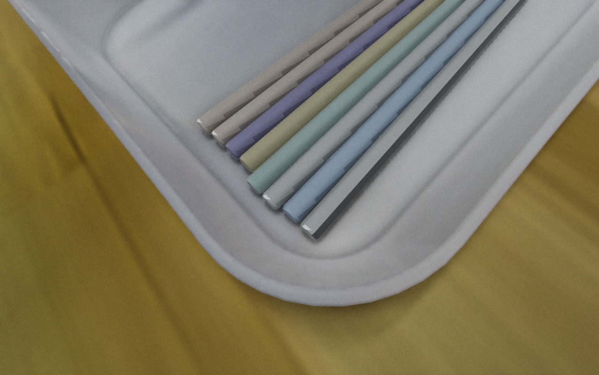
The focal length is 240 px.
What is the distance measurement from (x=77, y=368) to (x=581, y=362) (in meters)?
0.158

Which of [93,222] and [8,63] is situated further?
[8,63]

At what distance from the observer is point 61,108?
0.122 m

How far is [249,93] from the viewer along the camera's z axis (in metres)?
0.102

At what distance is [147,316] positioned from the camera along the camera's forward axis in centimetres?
8.6

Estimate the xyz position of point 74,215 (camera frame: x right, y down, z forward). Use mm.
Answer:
(-94, 12, 102)

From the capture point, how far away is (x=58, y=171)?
11.0cm

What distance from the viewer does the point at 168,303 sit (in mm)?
87

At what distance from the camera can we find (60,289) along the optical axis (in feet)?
0.302

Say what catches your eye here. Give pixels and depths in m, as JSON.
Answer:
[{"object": "light grey chopstick", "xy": [399, 75], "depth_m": 0.098}]

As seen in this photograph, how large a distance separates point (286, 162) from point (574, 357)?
0.347 ft

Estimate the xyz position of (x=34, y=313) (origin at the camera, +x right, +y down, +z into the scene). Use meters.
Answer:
(-0.098, 0.047, 0.090)

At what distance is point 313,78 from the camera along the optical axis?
0.101 m

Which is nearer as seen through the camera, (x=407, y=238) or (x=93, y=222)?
(x=407, y=238)

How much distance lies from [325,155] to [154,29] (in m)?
0.120

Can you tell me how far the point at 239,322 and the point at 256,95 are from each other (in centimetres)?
8.8

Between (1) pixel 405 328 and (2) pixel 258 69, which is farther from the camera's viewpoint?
(2) pixel 258 69

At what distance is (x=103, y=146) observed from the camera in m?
0.112
